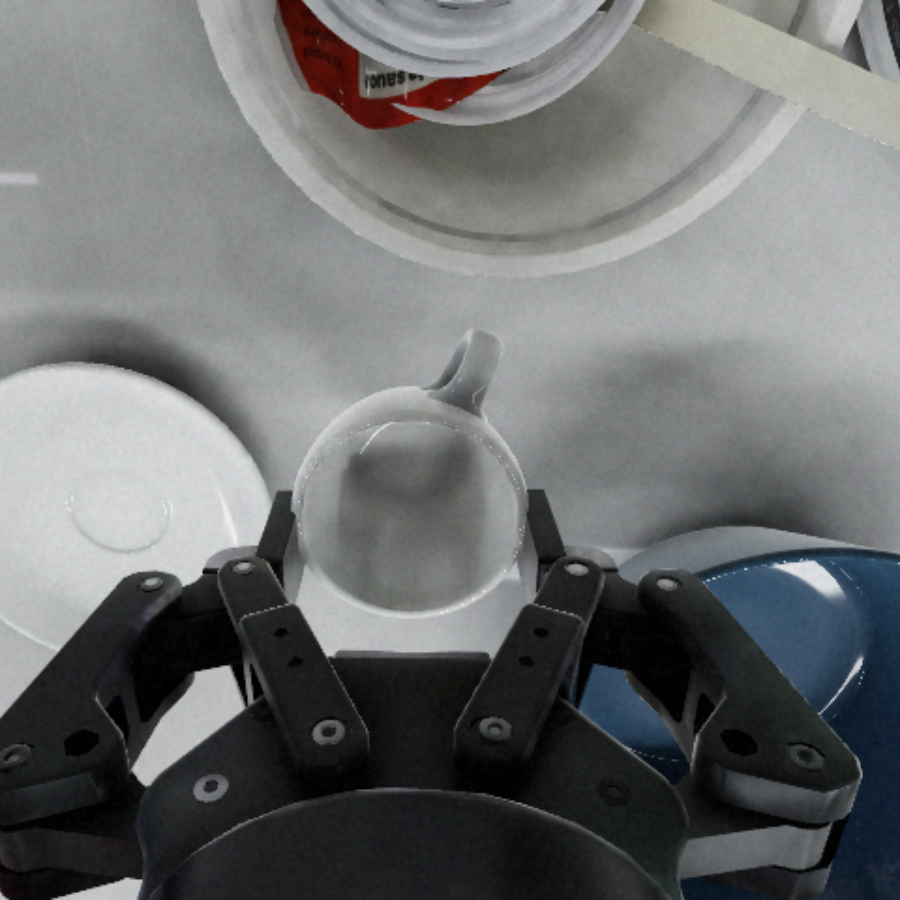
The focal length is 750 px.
**Tell me the width of the white small cup seen at (426, 480) in the real world.
A) 11.5 centimeters
B) 8.2 centimeters
C) 4.1 centimeters
D) 5.8 centimeters**
D) 5.8 centimeters

**Please tell me whether the plastic lid seen at (321, 8) or the white small cup seen at (426, 480) is farther from the camera.
A) the plastic lid
B) the white small cup**
B) the white small cup

**how far away is the pale beige strip seen at (773, 62) from the camera in this shot
A) 17.5 centimeters
B) 65.3 centimeters
C) 33.8 centimeters**
A) 17.5 centimeters

